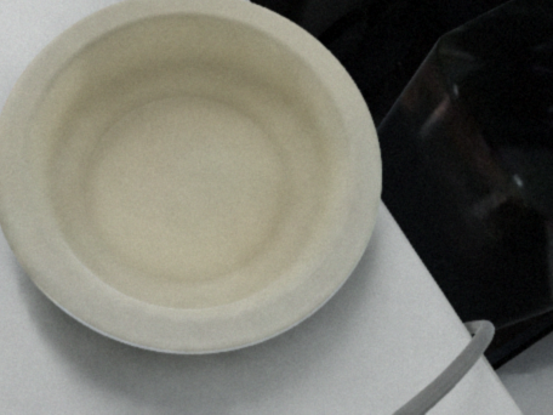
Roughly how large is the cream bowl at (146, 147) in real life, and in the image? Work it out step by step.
Physical size ≈ 15.6 cm
Edges: (53, 39), (321, 306)
Size in pixels = √((321 - 53)² + (306 - 39)²) = 378 px
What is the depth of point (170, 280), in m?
0.327
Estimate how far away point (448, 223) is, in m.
0.839
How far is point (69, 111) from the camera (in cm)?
33.2
